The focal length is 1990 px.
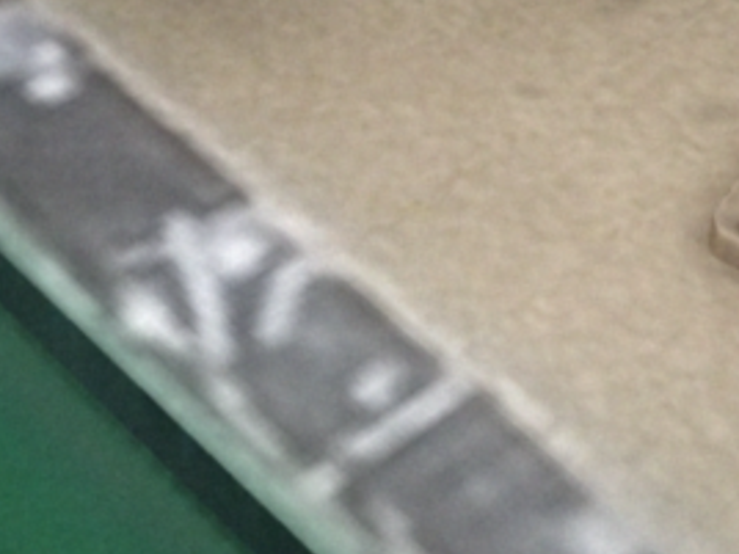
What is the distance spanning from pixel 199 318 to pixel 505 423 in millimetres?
39

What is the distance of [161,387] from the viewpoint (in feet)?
0.77

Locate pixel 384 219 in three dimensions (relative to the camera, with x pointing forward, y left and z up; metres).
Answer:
(0.254, -0.002, 0.007)

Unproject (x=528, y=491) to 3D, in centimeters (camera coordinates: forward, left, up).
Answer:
(22.8, -1.8, -2.4)

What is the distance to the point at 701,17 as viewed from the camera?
0.28 metres

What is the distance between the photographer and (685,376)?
24.1 cm

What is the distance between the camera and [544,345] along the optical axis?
0.24 metres

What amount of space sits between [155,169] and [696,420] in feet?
0.25

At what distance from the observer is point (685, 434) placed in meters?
0.23

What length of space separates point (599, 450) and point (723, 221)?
3.7 cm

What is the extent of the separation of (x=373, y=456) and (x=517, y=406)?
0.062 ft

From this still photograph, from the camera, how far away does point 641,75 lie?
27.5 centimetres

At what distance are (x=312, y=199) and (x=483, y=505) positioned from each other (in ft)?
0.17

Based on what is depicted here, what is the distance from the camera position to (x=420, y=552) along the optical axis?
22.1 centimetres

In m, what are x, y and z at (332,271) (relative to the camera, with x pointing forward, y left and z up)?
(0.248, 0.005, 0.001)

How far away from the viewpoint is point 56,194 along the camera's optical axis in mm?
254

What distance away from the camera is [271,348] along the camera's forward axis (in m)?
0.24
